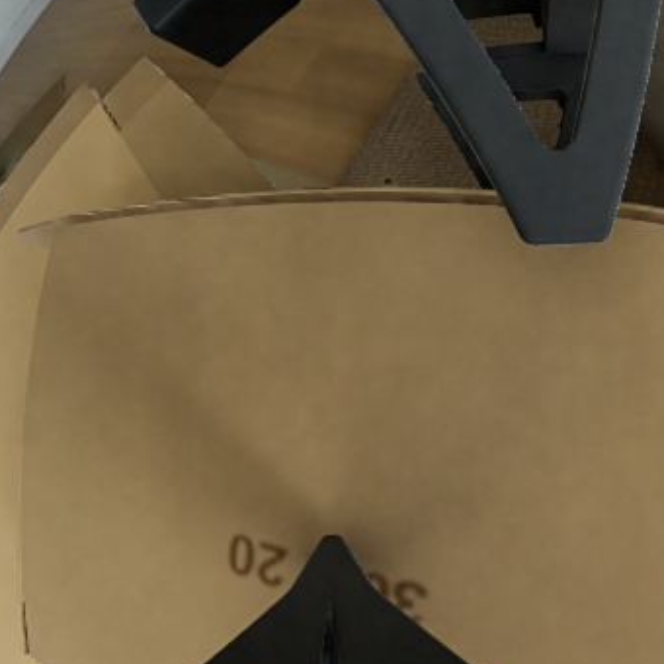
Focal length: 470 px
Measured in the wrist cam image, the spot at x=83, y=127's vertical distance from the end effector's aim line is 15.8 cm up.
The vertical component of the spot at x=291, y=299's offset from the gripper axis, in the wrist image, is 5.7 cm up.
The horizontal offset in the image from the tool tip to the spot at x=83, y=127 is 18.0 cm to the left.
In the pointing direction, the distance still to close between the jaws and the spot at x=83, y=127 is 23.6 cm.
